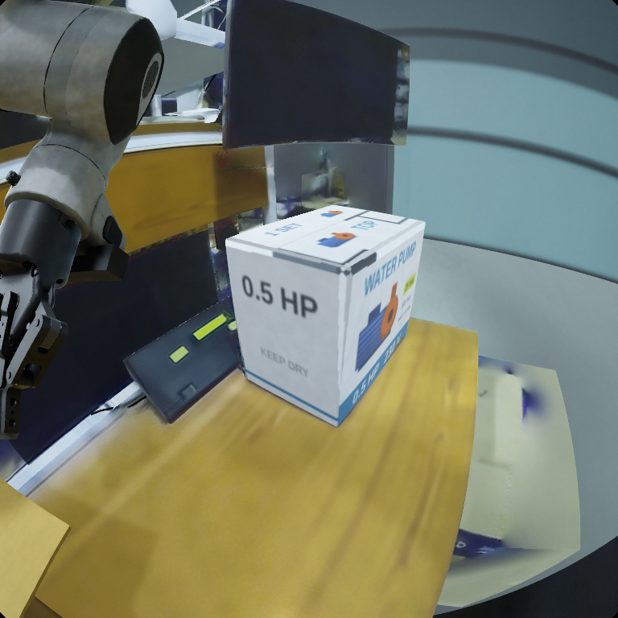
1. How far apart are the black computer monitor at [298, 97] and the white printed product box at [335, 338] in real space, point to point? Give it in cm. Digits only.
40.4
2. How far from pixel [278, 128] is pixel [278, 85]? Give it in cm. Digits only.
7.6
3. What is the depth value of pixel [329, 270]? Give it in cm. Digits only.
30.0
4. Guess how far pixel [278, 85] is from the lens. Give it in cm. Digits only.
39.0
